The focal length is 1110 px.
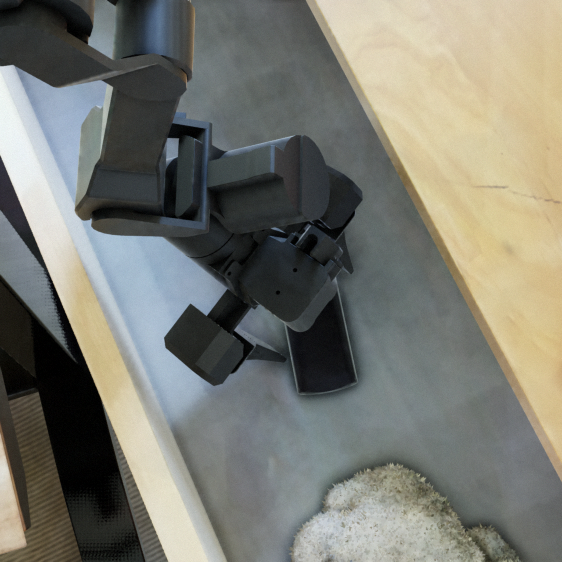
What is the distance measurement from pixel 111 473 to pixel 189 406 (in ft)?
1.36

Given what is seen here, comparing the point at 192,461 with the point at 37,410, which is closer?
the point at 192,461

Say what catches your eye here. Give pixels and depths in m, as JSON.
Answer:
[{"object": "stuffed plush animal", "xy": [415, 527], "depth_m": 0.818}]

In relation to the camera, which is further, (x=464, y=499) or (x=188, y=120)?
(x=464, y=499)

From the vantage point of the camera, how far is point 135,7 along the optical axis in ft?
1.77

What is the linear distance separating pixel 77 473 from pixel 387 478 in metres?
0.54

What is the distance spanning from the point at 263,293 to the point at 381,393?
17.4cm

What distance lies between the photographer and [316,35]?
1002 mm

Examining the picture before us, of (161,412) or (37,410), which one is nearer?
(161,412)

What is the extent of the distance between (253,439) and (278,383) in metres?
0.05

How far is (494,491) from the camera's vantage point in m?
0.89

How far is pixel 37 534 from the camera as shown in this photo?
141.1 cm

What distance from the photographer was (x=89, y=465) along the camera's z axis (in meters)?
1.29

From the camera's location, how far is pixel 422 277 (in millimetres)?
936

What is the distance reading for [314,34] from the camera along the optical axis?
1.00m

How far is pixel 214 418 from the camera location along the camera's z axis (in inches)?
35.79

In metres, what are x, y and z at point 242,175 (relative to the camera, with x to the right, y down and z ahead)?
(-0.025, -0.067, 0.713)

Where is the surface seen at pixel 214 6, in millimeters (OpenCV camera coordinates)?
(-60, -250, 1013)
